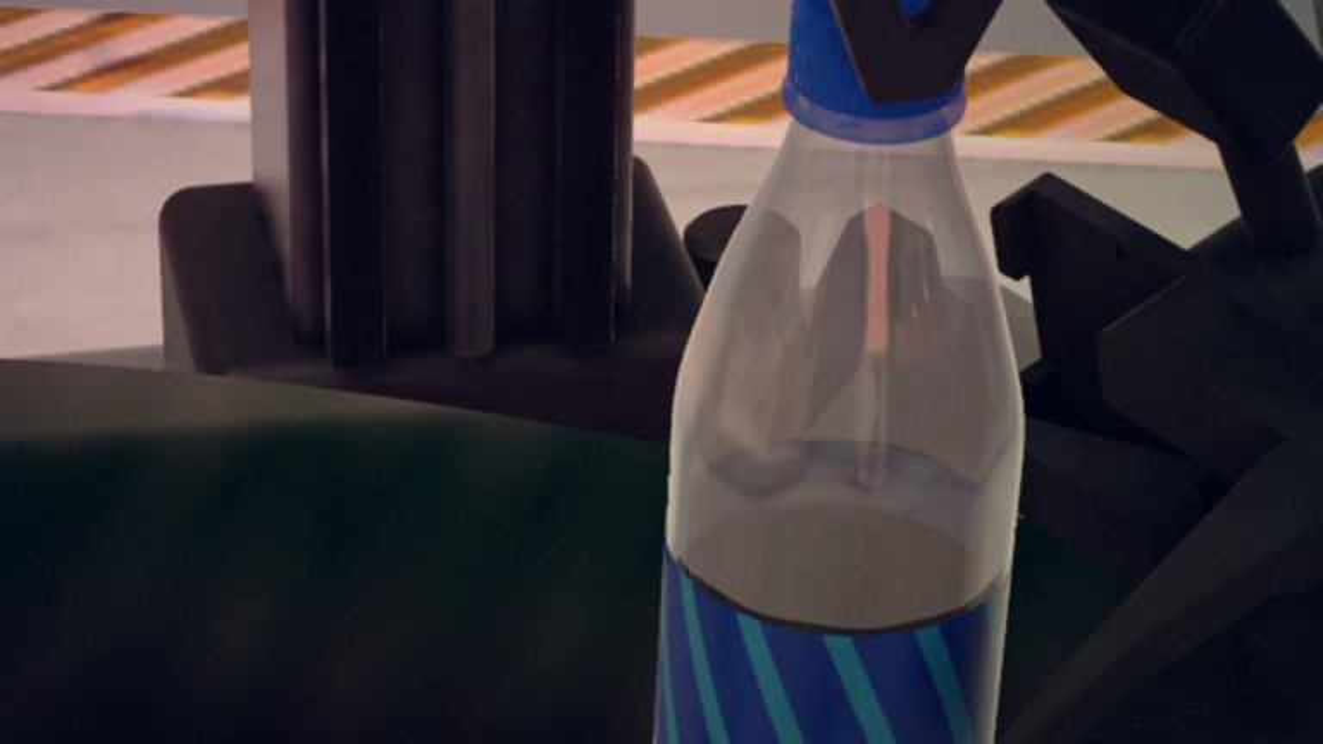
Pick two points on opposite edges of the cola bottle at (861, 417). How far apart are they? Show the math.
True span ≈ 6.2 cm
Opposite edges: (673, 405), (1023, 428)
Span in pixels = √((1023 - 673)² + (428 - 405)²) = 351 px
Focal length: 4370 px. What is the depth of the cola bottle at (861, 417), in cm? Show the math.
Distance from the camera = focal length · true span / span in pixels = 4370 · 6.2 / 351 = 77.2 cm
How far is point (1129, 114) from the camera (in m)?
2.035
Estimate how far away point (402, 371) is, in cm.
128.6
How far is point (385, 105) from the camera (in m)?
1.253
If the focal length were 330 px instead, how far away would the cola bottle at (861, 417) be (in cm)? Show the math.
Distance from the camera = focal length · true span / span in pixels = 330 · 6.2 / 351 = 5.8 cm
